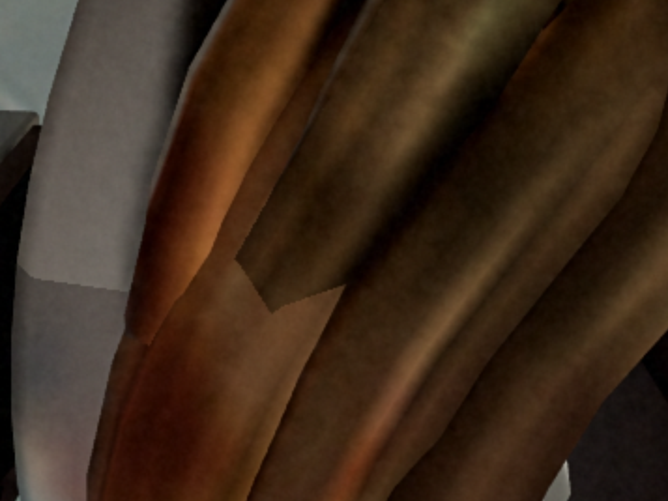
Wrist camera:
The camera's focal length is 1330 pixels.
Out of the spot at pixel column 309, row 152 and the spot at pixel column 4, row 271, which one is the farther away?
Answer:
the spot at pixel column 4, row 271
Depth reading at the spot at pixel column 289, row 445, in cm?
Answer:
~5 cm
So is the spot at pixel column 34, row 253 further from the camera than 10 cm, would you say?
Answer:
no
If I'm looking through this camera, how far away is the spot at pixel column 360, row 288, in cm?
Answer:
~4 cm
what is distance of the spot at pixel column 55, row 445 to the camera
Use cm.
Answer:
~7 cm
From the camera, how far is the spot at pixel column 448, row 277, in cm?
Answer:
~4 cm
